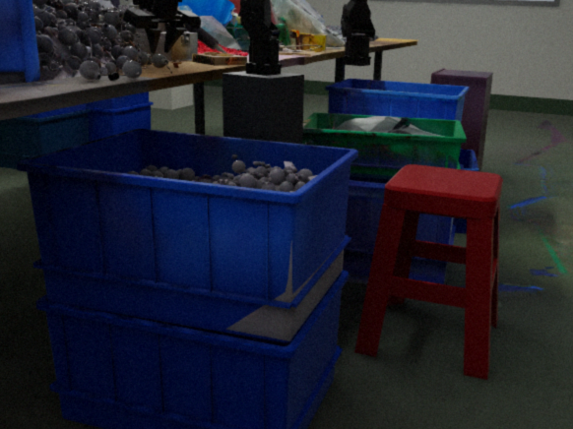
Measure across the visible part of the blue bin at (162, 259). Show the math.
Actual span ~ 62.8 cm
Edges: (34, 218), (344, 248)
Span in the image = sqrt((344 - 34)**2 + (248 - 218)**2) = 311 px
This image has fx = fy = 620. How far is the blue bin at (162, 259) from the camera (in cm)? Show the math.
Distance = focal length * actual span / span in the image = 620 * 62.8 / 311 = 125.2 cm
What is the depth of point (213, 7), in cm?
220.6
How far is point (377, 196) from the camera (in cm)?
205.6
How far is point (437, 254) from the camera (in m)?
1.86
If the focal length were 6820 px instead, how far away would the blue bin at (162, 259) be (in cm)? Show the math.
Distance = focal length * actual span / span in the image = 6820 * 62.8 / 311 = 1377.2 cm
